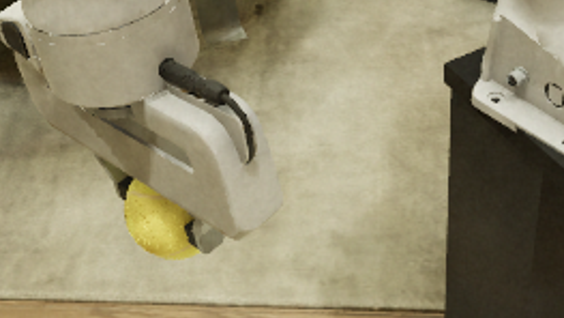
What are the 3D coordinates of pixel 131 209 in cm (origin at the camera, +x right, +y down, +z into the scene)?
(-9.3, 3.1, 59.3)

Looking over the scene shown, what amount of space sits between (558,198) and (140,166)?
0.497 m

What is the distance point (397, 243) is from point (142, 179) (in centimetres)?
83.4

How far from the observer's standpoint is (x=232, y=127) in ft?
1.577

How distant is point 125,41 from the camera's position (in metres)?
0.483

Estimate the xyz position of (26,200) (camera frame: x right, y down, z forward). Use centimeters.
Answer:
(-40.0, 6.6, 148.7)

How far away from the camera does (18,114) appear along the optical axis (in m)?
1.646

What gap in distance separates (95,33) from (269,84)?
116.3 cm

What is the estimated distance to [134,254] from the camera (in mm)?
1384

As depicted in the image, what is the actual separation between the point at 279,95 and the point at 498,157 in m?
0.707

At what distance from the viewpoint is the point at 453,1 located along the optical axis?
1757 millimetres

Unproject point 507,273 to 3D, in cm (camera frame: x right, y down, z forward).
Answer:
(23.1, 11.8, 102.5)

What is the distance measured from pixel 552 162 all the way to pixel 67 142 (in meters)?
0.945

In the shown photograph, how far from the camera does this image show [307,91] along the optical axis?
1.614 metres

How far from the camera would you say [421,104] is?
1.563m

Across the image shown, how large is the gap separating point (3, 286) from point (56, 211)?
155mm

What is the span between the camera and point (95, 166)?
1.530 m

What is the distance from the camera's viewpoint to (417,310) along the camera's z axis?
1.273 meters
